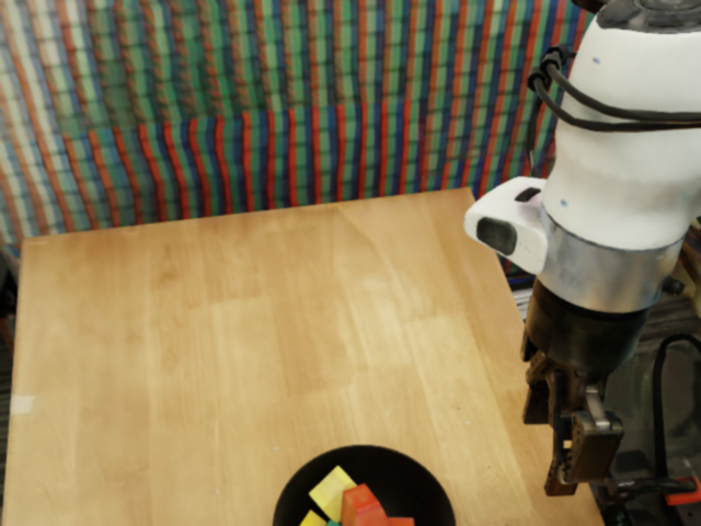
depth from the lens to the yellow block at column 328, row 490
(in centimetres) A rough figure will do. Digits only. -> 86
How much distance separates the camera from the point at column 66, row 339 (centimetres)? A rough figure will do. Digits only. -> 105
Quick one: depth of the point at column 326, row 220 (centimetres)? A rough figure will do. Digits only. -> 119
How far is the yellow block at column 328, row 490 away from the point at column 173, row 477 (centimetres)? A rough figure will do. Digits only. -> 18
